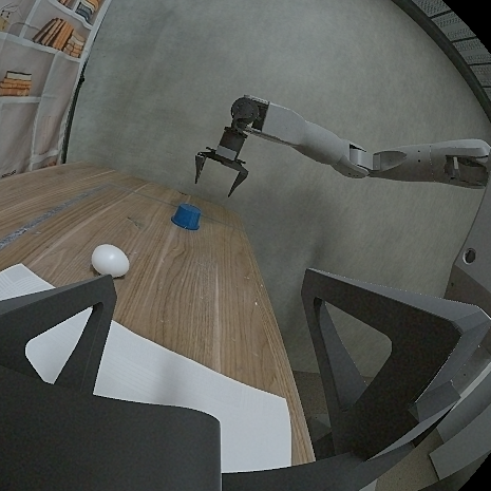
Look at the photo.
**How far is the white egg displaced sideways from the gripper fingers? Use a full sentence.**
The off-center distance of the white egg from the gripper centerline is 5.9 inches left.

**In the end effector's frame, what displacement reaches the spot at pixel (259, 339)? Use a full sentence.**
Reaching the spot at pixel (259, 339) means the fingers travel 2.7 inches right, 7.8 inches down and 5.9 inches forward.

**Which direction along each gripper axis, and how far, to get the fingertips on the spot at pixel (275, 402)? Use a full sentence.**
The gripper should go 2.9 inches right, 7.8 inches down and 1.6 inches forward.

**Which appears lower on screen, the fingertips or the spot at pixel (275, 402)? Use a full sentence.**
In the picture, the spot at pixel (275, 402) appears lower than the fingertips.

